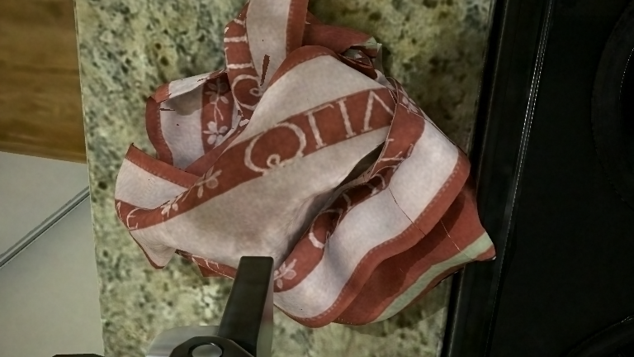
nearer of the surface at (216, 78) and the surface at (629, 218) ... The surface at (629, 218)
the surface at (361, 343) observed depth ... 21.2in
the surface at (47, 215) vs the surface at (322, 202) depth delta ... 33.4in
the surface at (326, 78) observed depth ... 15.2in
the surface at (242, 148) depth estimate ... 15.0in
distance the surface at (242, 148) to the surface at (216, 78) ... 4.1in
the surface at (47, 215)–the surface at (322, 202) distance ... 38.7in
